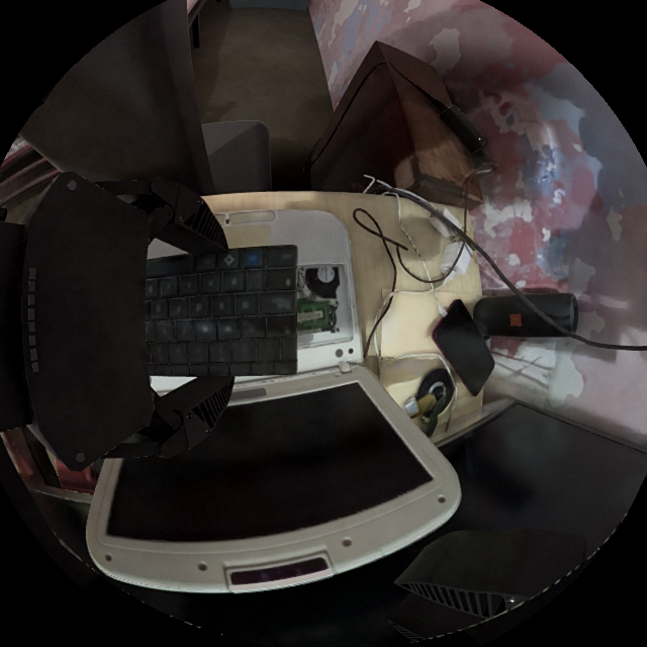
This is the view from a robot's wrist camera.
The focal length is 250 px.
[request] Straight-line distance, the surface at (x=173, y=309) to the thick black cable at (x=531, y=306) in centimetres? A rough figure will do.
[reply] 34
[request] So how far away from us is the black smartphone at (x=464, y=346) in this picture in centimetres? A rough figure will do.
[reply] 35
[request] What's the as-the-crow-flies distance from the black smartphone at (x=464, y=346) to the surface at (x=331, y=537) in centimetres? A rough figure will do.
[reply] 34
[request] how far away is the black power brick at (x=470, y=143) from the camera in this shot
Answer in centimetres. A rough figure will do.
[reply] 31
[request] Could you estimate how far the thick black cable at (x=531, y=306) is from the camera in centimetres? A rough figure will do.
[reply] 21
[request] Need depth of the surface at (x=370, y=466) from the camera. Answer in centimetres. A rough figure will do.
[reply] 16
